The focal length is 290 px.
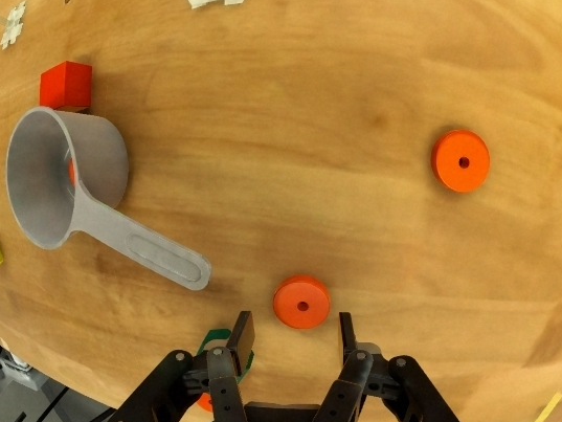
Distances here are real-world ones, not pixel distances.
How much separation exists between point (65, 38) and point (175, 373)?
26.6 cm

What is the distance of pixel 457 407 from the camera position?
0.645 feet

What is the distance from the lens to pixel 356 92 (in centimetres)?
15.4

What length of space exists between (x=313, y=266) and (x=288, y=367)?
0.302ft

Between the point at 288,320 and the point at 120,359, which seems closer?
the point at 288,320

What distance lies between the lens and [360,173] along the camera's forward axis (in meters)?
0.164

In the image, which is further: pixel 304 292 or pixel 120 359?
pixel 120 359

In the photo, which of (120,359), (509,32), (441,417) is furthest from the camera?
(120,359)

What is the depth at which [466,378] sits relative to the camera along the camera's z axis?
0.187 m

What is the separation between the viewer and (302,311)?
179 mm

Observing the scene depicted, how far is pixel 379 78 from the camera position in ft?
0.490

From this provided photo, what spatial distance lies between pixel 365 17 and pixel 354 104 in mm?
57

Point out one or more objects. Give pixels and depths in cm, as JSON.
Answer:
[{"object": "orange disc", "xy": [318, 304], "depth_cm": 17.6}, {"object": "red block", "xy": [58, 89], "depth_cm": 14.8}, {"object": "grey container", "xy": [71, 211], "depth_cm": 18.6}]

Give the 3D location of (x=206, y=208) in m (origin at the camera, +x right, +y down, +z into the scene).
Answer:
(-0.048, -0.002, 0.183)

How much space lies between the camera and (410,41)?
0.140 meters

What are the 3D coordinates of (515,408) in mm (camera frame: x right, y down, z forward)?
(260, 218, 189)

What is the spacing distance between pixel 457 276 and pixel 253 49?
7.83 inches

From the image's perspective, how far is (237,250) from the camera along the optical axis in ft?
0.613
